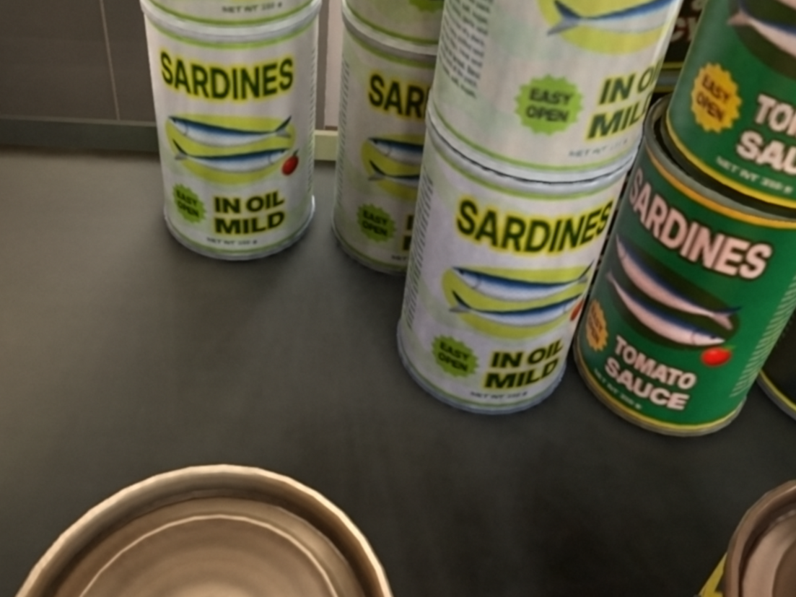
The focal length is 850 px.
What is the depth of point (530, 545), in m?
0.220
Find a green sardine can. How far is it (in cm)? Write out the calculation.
Location: (690, 260)
Edge pixels: (611, 234), (782, 328)
Apparent size = √((782 − 611)² + (328 − 234)²) = 195 px
Actual size ≈ 5.0 cm
Depth = focal length × actual size ÷ apparent size = 850 × 5.0 ÷ 195 = 21.8 cm
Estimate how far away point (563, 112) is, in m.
0.184
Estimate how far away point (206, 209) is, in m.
0.278
